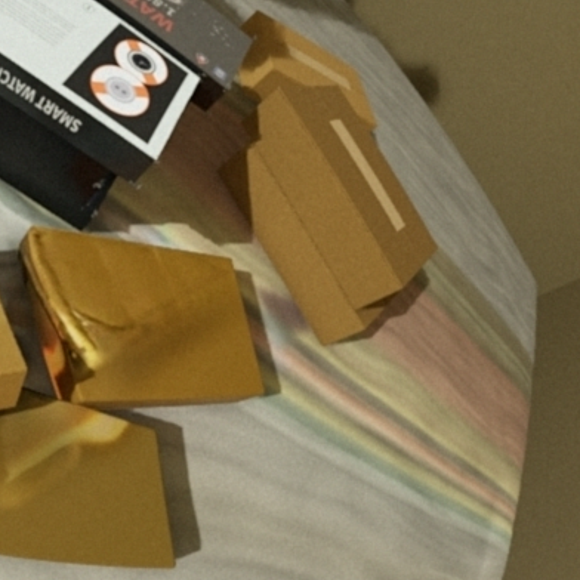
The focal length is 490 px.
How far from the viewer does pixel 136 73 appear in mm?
276

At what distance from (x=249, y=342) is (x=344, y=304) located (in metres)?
0.115

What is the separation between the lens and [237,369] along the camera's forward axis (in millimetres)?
352

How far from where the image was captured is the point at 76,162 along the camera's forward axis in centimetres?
28.3

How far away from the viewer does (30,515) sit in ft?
0.720

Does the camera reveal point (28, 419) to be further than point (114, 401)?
No

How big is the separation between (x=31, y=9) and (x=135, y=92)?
8.6 cm

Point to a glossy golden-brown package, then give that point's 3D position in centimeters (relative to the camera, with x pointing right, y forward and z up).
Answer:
[164, 330], at (-8.3, 32.1, -2.7)

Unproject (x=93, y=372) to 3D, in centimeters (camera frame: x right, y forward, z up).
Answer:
(-11.6, 27.3, -4.9)

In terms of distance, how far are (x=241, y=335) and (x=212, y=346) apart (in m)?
0.031

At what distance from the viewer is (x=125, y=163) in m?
0.267

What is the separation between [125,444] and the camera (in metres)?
0.277

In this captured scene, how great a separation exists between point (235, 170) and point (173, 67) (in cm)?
15.9

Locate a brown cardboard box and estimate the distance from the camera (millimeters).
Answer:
(383, 252), 410 millimeters

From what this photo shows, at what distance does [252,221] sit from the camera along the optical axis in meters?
0.468

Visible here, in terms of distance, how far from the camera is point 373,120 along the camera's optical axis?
658 millimetres

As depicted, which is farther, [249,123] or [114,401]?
[249,123]

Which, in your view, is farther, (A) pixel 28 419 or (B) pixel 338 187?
(B) pixel 338 187

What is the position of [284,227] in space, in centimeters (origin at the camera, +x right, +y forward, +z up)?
(-0.5, 45.1, 5.8)
